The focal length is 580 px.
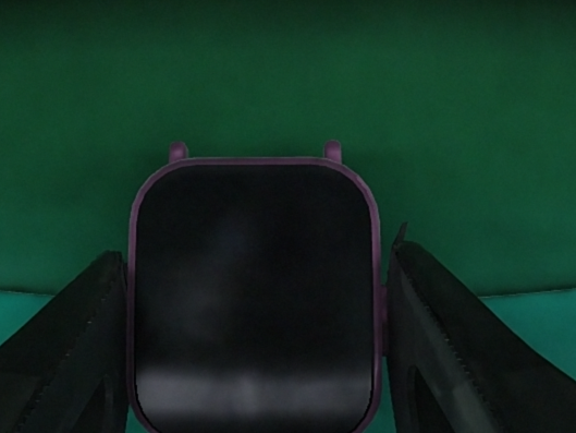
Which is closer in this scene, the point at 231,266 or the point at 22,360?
the point at 22,360

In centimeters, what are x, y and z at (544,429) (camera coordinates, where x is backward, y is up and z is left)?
(-4.6, -1.9, -2.2)

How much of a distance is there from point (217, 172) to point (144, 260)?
17mm

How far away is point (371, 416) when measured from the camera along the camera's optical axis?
8.1 cm

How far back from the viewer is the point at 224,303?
0.270ft

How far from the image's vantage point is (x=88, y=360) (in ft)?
0.22

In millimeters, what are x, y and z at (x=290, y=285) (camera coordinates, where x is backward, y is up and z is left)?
(-83, -10, 0)

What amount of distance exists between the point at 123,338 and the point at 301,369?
26mm

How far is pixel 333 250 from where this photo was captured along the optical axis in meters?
0.08

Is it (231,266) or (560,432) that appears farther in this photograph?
(231,266)

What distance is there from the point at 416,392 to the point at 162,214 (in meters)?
0.04

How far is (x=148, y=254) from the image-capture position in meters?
0.08

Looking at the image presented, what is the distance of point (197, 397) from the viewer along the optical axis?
3.17 inches

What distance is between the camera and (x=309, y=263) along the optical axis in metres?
0.08

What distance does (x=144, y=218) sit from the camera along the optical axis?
0.274 feet

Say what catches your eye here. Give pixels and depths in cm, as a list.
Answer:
- watch (267,336): 8.2 cm
